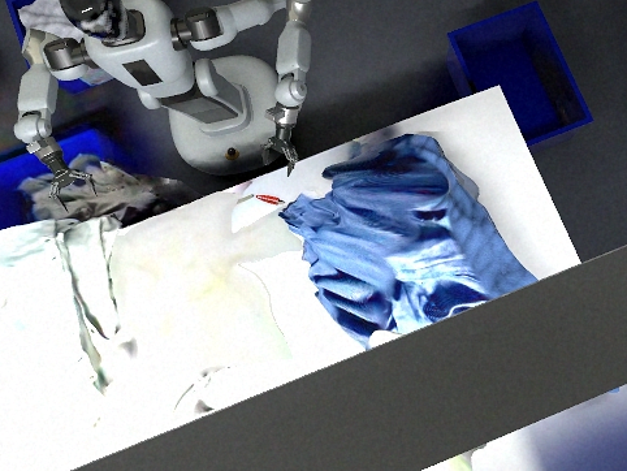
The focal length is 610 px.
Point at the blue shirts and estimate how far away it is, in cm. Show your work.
Pixel: (423, 158)
Endpoints: (405, 200), (419, 135)
Size in pixels = √((419 − 405)² + (200 − 135)²) = 66 px
Real size ≈ 24.5 cm
Distance = focal length × real size / size in pixels = 610 × 24.5 / 66 = 226.4 cm
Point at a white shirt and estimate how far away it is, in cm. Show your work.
Pixel: (198, 322)
Endpoints: (197, 199), (220, 365)
Size in pixels = √((220 − 197)² + (365 − 199)²) = 168 px
Real size ≈ 58.7 cm
Distance = focal length × real size / size in pixels = 610 × 58.7 / 168 = 213.1 cm
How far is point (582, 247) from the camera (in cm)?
304.1
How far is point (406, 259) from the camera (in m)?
2.139
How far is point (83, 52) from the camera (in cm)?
187.7
